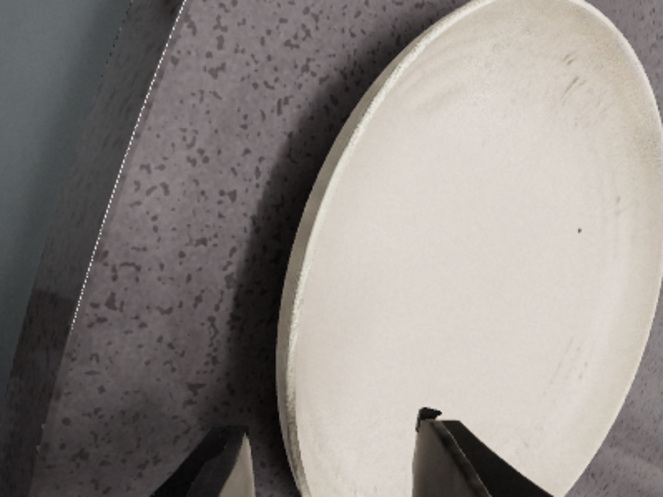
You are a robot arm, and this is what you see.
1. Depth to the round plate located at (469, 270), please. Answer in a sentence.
Seen from the camera, the round plate located at (469, 270) lies at a depth of 21.6 cm.
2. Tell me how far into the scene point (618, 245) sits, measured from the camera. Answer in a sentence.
The distance from the camera to point (618, 245) comes out to 26.5 cm.
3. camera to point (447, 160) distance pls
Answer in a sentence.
The range from the camera to point (447, 160) is 19.9 cm.
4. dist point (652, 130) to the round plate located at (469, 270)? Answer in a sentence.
The Euclidean distance from point (652, 130) to the round plate located at (469, 270) measures 9.9 cm.
